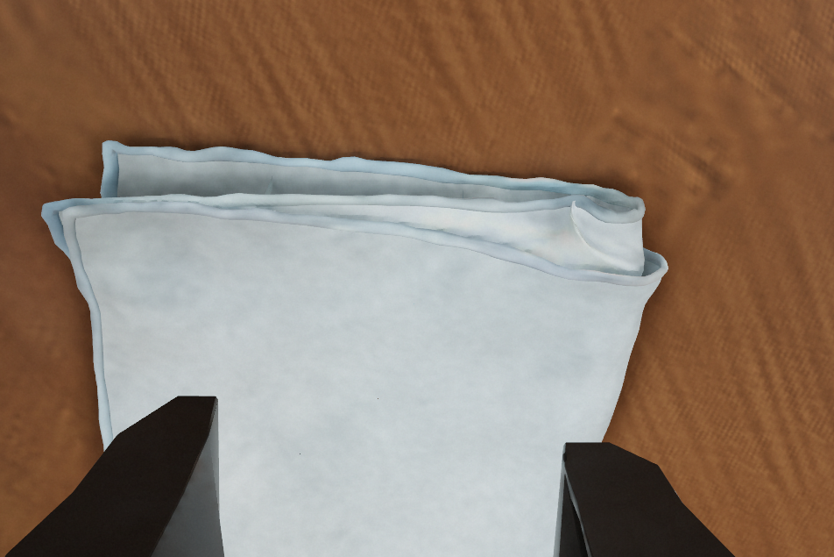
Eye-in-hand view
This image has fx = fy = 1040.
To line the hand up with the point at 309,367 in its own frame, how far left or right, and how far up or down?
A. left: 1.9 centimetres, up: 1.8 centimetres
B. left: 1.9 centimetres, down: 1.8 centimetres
B

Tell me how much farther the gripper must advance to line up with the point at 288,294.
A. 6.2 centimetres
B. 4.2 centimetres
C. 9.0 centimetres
A

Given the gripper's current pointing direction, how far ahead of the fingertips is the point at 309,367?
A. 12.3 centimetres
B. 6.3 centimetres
B

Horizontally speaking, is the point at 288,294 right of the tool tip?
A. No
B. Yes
A

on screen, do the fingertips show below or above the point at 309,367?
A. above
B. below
B

